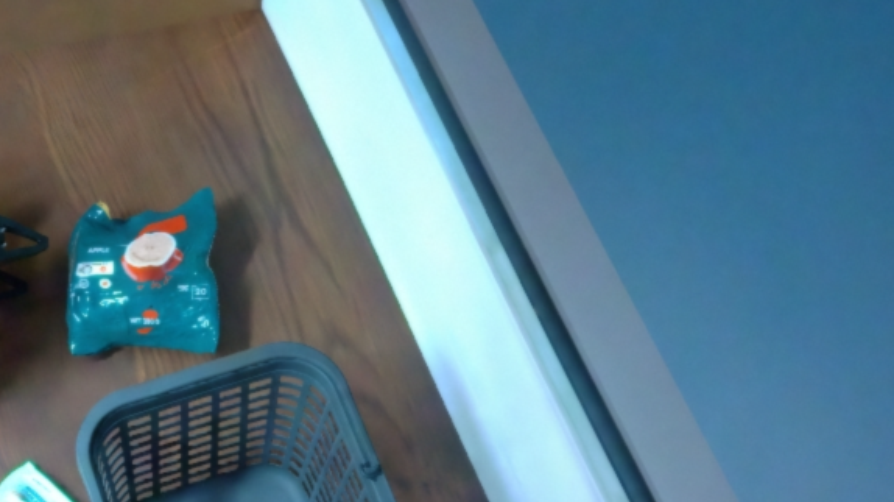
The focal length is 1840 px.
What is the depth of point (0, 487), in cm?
216.8
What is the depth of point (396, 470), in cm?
226.4
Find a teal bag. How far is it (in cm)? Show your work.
Location: (172, 289)
Endpoints: (70, 272), (211, 270)
Apparent span = sqrt((211 - 70)^2 + (272 - 270)^2) = 141 px
Actual span ≈ 17.2 cm
Distance from the camera = focal length * actual span / apparent span = 1840 * 17.2 / 141 = 224.5 cm
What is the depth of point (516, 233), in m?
2.04
